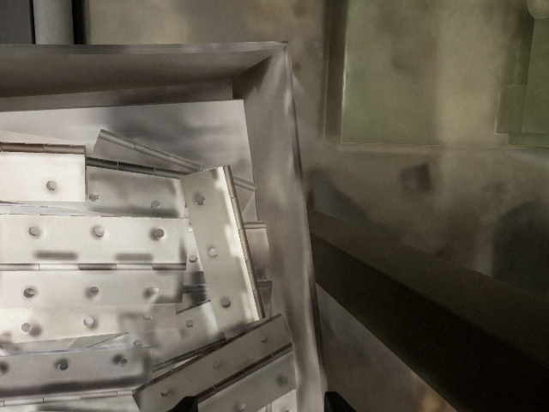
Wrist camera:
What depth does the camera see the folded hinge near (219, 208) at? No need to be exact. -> 19 centimeters from the camera.
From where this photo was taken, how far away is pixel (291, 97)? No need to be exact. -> 14 centimeters or so.
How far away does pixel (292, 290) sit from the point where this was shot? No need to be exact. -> Roughly 18 centimeters from the viewpoint.
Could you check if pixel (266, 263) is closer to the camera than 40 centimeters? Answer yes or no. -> yes
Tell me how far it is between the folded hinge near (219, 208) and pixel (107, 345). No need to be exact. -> 8 centimeters
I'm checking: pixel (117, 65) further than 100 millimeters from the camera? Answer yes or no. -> yes
